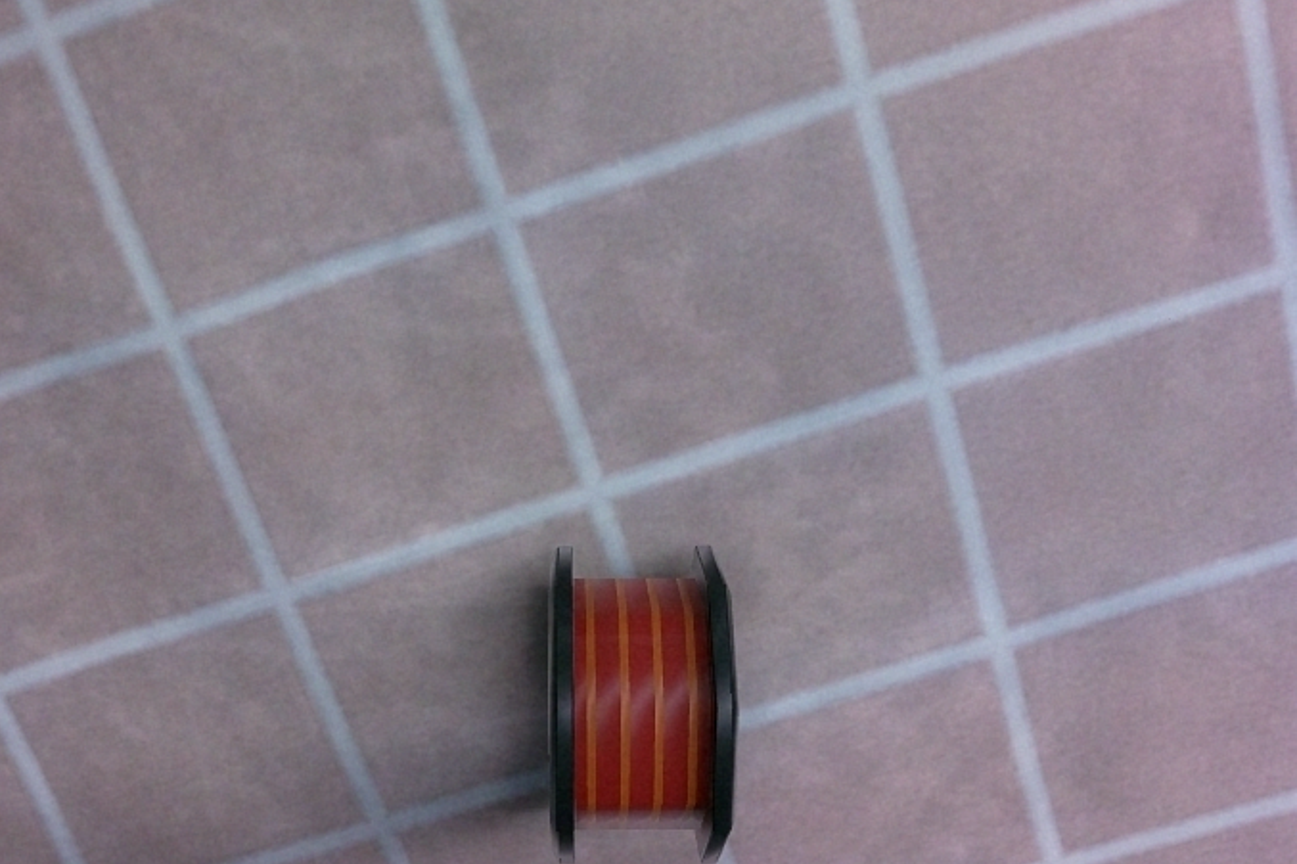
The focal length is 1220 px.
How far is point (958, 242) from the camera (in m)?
0.16
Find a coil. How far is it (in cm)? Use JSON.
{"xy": [652, 650], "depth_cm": 14.7}
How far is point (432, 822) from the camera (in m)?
0.19
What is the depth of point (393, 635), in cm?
17.8
